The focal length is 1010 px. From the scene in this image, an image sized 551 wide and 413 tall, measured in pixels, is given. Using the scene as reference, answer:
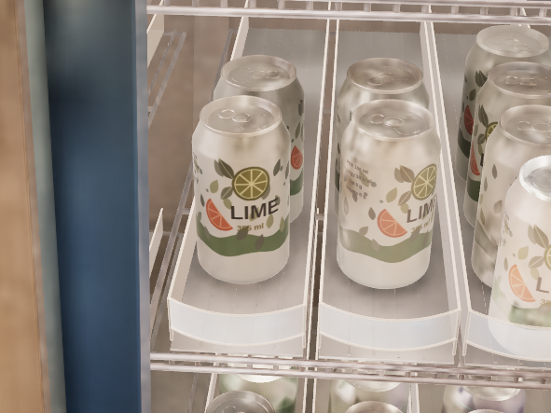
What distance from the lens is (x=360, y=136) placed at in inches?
25.66

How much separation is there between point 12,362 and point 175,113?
2.292 ft

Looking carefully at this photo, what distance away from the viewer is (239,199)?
0.66 meters

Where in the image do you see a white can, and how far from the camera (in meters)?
[405,191], 0.655 meters

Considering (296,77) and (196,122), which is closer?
(296,77)

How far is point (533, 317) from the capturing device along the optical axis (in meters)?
0.62

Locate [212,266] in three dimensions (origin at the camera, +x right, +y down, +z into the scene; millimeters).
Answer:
(-44, 41, 704)

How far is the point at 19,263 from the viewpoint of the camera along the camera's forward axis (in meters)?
0.52

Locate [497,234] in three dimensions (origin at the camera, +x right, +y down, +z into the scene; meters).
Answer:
(0.148, 0.019, 0.675)

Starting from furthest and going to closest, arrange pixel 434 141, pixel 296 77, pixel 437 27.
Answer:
1. pixel 437 27
2. pixel 296 77
3. pixel 434 141

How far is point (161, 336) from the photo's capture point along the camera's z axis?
1232 millimetres

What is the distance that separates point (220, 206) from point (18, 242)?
18.7 cm

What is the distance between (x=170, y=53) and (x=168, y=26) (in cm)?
3.2

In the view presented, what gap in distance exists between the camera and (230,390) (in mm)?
822

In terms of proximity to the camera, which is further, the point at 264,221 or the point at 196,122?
the point at 196,122

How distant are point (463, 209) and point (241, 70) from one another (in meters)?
0.20

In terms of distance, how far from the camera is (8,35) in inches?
18.30

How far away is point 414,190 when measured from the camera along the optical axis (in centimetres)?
65.7
